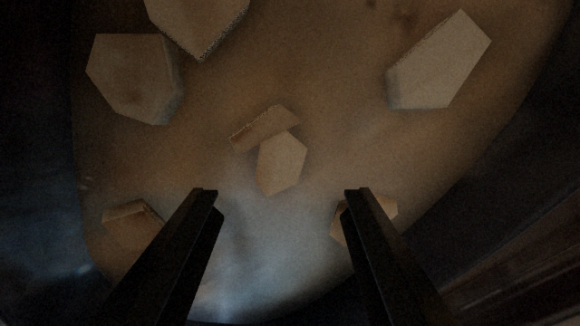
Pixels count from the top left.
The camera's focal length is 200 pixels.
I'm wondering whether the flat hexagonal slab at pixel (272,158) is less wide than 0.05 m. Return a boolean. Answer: True
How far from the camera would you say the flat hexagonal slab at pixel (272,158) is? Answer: I'd say 0.101 m.
